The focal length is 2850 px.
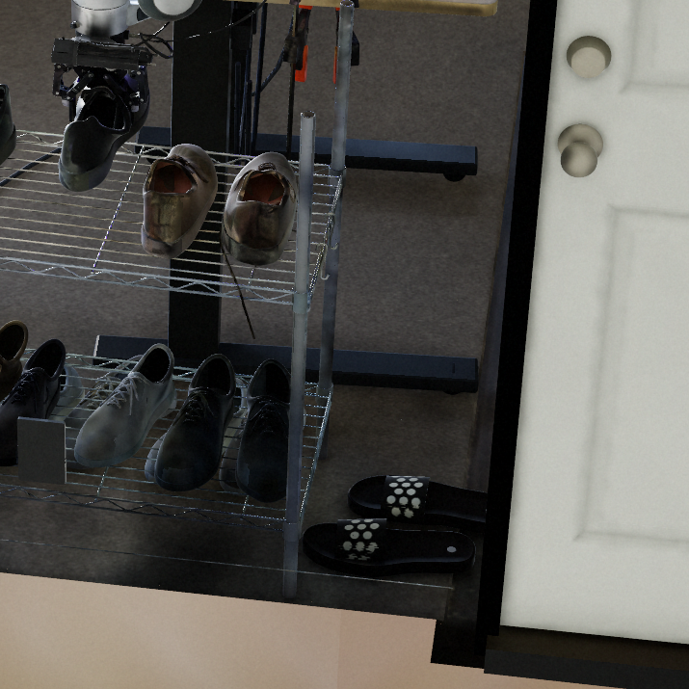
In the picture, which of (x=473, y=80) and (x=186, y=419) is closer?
(x=186, y=419)

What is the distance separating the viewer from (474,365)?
514.3cm

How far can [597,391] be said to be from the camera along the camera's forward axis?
428.5cm

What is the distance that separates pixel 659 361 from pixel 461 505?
70.9 centimetres

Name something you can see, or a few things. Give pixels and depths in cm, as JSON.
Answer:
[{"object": "wire shoe rack", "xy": [339, 176], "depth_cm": 464.3}, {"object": "pale grey shoe", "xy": [145, 399], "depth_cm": 470.4}, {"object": "black shoe", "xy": [110, 117], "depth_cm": 446.3}, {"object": "polka dot slide", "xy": [407, 551], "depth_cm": 472.6}, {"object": "brown shoe", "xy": [251, 240], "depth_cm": 436.8}, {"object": "dark trainer", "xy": [196, 446], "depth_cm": 461.9}]

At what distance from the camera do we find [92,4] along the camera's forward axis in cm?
427.5

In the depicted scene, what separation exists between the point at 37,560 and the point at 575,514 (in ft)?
3.002

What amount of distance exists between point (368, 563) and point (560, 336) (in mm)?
660

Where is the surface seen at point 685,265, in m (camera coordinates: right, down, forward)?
(0.495, -0.115, 4.137)

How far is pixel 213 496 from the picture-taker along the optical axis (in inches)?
191.38

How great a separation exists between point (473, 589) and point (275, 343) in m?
0.775

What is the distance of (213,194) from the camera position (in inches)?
178.39

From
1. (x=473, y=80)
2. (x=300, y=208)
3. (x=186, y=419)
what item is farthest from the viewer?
(x=473, y=80)

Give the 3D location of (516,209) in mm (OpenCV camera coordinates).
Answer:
(248, -194, 4094)

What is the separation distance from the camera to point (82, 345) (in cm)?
522.9

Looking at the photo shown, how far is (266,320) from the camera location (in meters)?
5.325

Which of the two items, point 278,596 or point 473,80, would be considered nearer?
point 278,596

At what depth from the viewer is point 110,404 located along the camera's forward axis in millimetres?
4678
